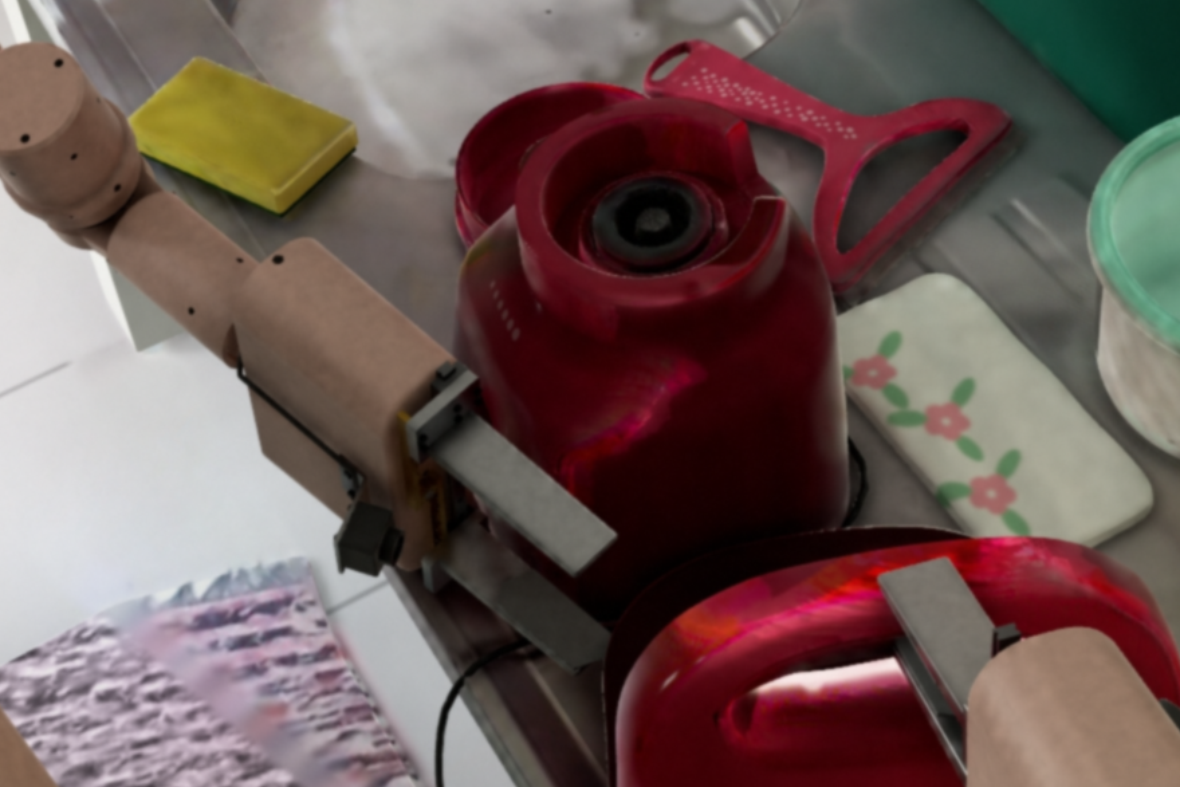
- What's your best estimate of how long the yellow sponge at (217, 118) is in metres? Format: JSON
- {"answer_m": 0.11}
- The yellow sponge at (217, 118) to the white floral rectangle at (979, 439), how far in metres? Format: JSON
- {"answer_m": 0.46}
